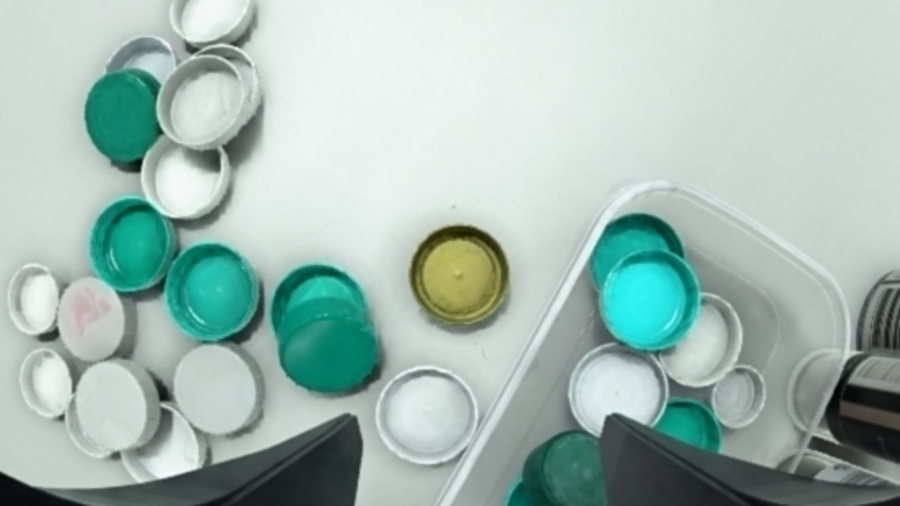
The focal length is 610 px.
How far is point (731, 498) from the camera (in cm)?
6.1
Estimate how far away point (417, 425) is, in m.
0.245
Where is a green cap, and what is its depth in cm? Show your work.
Position in the image: (329, 342)
Endpoints: (277, 344), (377, 344)
Span in the image = 377 - 277 = 100 px
Real span ≈ 3.9 cm
Depth = focal length · real span / span in the image = 610 · 3.9 / 100 = 23.8 cm
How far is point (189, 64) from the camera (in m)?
0.232
